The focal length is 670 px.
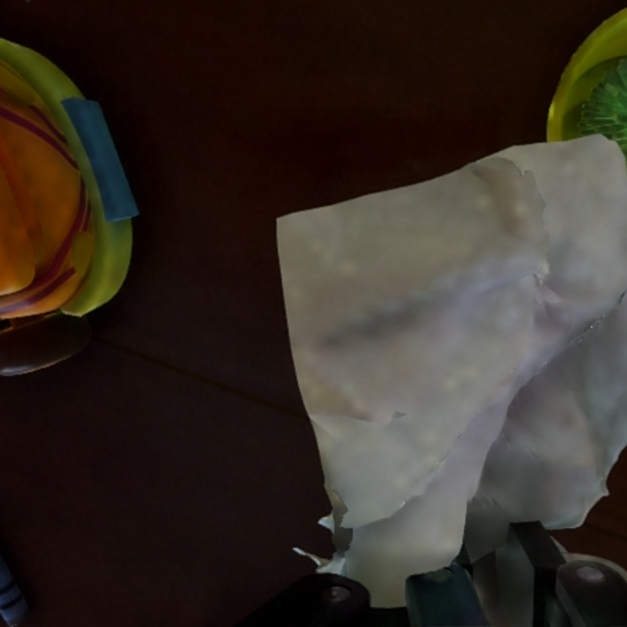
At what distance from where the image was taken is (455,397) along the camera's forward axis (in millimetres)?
114

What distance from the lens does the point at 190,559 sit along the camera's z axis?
0.765ft

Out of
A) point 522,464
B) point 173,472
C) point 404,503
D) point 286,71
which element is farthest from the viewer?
point 173,472

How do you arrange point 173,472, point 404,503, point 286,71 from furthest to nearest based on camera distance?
1. point 173,472
2. point 286,71
3. point 404,503

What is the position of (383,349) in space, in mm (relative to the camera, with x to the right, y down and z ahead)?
(12, 6, 116)

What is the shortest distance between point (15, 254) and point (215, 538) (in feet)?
0.414

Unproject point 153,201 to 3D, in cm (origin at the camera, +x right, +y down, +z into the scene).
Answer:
(-4.8, -3.3, 20.7)

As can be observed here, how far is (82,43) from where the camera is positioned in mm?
199

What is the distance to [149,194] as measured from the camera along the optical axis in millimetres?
207

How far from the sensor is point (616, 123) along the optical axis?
167 mm

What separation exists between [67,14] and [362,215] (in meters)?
0.132

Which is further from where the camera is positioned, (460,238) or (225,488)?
(225,488)

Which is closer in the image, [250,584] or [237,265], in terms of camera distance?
[237,265]

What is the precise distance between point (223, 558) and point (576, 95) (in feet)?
0.612

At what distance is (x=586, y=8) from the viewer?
188mm

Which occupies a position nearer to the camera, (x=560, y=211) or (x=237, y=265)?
(x=560, y=211)

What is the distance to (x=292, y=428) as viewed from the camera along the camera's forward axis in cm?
22.0

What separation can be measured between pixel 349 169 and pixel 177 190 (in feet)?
0.171

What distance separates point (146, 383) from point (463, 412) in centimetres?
13.4

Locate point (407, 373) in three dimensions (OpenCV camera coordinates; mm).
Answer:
(16, 11, 116)

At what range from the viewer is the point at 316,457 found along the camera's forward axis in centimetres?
22.2

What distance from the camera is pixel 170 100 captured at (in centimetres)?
20.1

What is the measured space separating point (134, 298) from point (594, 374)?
0.457ft
